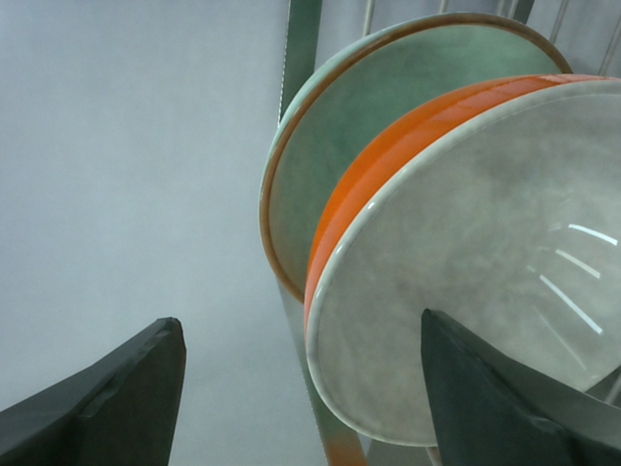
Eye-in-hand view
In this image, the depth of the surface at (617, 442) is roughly 7cm.
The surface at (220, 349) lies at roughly 39cm from the camera.
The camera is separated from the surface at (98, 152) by 29cm.
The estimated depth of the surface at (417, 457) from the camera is 41cm.
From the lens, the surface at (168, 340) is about 13cm away.
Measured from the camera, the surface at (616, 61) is 21cm away.
